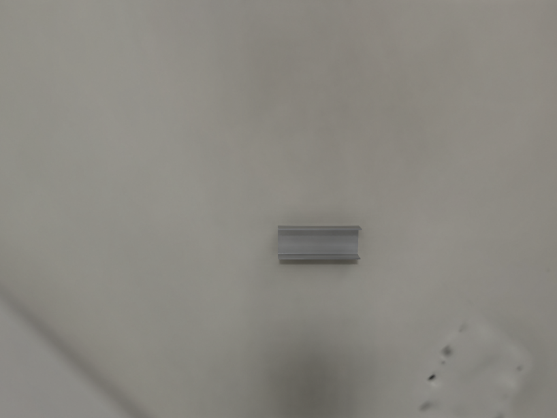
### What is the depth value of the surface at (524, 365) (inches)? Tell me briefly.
Maybe 7.5 inches.

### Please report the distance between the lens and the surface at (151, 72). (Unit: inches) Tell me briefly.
Close to 6.4 inches.

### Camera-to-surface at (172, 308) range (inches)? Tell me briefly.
The camera is 7.2 inches from the surface at (172, 308).

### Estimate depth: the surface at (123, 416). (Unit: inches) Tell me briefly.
That's 7.5 inches.

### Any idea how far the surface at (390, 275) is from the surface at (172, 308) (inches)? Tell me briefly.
Roughly 3.7 inches.

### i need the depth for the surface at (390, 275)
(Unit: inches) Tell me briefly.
Estimated at 7.1 inches.

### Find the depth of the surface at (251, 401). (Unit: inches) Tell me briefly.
It's 7.5 inches away.

